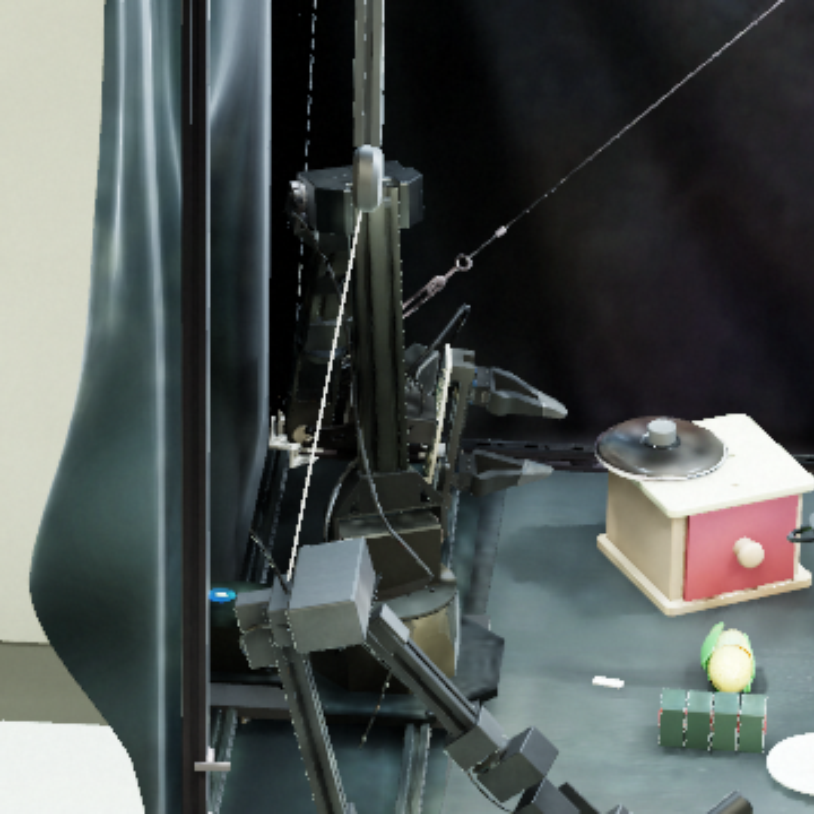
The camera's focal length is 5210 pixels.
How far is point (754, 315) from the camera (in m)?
4.899
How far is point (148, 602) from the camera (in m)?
4.123
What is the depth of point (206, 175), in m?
4.001
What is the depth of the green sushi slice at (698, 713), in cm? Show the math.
True size ≈ 4.9 cm
Opposite edges: (698, 691), (698, 748)
Size in pixels = 748 - 691 = 57 px
Distance from the camera = focal length * true size / size in pixels = 5210 * 4.9 / 57 = 447.9 cm
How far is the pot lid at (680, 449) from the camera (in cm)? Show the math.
True size ≈ 12.1 cm
Opposite edges: (595, 449), (727, 449)
Size in pixels = 727 - 595 = 132 px
Distance from the camera = focal length * true size / size in pixels = 5210 * 12.1 / 132 = 477.6 cm
